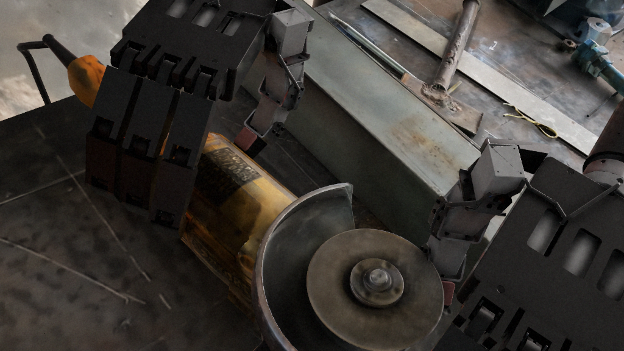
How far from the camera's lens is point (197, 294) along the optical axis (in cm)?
59.5

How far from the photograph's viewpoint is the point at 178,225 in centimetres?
52.9

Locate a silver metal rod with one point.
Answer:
(365, 41)

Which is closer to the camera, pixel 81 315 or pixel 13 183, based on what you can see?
pixel 81 315

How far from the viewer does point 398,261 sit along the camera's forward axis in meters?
0.505

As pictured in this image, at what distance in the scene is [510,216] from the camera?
0.425 m

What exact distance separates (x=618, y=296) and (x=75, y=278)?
46.7 cm

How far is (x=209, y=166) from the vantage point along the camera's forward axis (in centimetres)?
57.0

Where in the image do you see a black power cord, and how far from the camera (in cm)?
(27, 53), 77.7 cm

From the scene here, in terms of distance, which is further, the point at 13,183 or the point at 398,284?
the point at 13,183

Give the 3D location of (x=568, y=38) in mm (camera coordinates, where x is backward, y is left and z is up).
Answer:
(-1026, -436, 233)

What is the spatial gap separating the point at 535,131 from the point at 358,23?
0.314 m

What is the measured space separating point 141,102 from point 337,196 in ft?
0.626

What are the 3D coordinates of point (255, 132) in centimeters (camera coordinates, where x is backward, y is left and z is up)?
(-63.5, 5.9, 4.5)

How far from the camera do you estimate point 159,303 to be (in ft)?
1.908

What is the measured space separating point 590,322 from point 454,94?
54.0 cm

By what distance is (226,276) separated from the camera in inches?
21.97

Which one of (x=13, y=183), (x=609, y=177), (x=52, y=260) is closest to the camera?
(x=609, y=177)

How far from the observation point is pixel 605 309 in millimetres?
391
